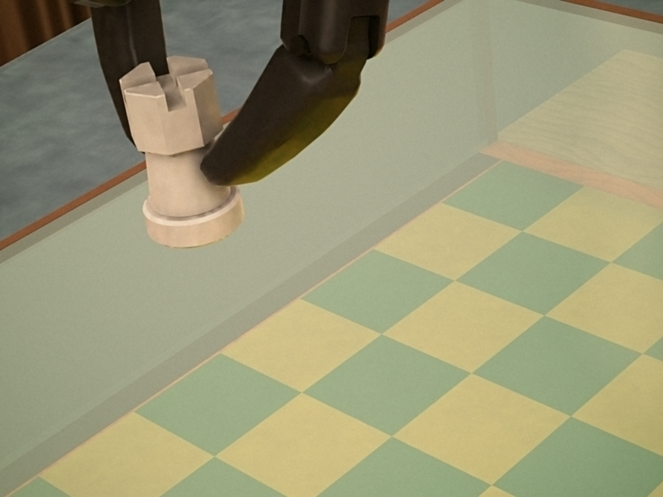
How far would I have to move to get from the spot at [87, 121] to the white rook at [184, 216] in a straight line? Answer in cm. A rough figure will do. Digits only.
39
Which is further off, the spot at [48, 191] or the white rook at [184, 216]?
spot at [48, 191]
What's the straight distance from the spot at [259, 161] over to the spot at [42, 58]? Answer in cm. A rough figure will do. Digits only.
49
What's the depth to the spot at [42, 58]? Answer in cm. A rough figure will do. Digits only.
78
